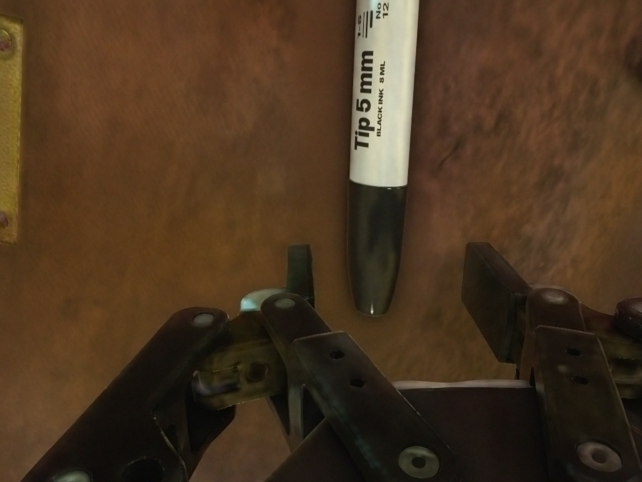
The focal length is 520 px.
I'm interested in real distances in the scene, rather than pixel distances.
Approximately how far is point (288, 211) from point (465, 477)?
131 mm

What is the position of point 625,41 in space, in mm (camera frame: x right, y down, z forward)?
(104, -68, 179)

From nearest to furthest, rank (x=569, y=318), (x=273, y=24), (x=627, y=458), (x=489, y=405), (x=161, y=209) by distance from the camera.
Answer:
1. (x=627, y=458)
2. (x=489, y=405)
3. (x=569, y=318)
4. (x=273, y=24)
5. (x=161, y=209)

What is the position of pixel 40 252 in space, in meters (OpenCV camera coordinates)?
(-0.108, 0.004, 0.198)

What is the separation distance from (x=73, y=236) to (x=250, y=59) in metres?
0.094

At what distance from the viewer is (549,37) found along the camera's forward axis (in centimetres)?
17.8

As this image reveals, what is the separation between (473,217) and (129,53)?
0.136 m

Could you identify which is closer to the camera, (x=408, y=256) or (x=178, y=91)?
(x=178, y=91)

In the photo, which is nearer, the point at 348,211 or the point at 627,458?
the point at 627,458

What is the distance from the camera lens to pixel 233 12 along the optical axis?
171 mm

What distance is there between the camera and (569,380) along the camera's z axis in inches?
3.51

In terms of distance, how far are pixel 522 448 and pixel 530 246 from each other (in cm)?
13.5

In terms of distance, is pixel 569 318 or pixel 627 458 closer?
pixel 627 458

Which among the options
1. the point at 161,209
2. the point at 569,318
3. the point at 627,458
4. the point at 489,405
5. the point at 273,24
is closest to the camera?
the point at 627,458

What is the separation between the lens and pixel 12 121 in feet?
0.593

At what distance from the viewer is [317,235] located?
0.656ft

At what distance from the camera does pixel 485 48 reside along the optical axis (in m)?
0.178

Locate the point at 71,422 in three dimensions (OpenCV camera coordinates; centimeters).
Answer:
(-11.0, 8.0, 22.7)

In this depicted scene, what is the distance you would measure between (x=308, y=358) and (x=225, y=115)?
0.115 meters

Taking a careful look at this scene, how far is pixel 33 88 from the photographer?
0.582 ft

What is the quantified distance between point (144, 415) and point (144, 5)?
0.137 metres

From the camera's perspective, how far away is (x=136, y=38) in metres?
0.173

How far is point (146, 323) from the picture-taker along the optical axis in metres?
0.211
